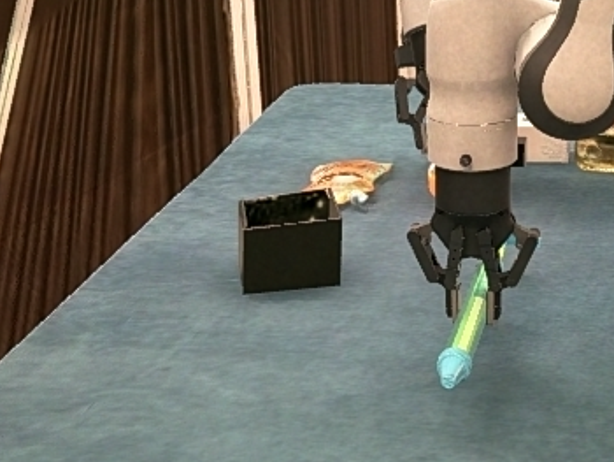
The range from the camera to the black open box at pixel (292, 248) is 1.76 m.
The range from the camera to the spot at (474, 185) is 1.47 m.
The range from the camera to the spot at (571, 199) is 2.03 m.
